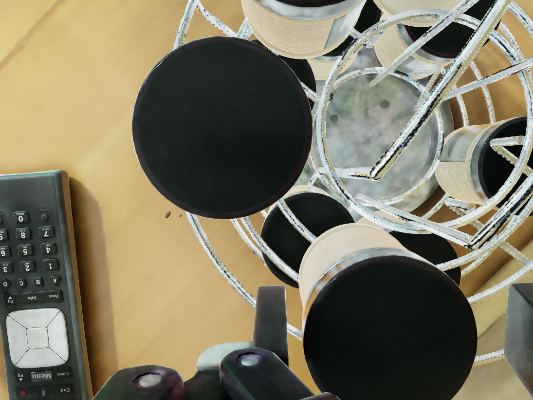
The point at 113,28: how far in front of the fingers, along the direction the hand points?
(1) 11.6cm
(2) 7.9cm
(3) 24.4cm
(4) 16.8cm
3
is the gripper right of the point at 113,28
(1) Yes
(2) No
1
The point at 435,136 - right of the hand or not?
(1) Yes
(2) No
1
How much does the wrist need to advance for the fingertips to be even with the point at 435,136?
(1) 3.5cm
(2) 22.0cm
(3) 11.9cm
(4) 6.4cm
2
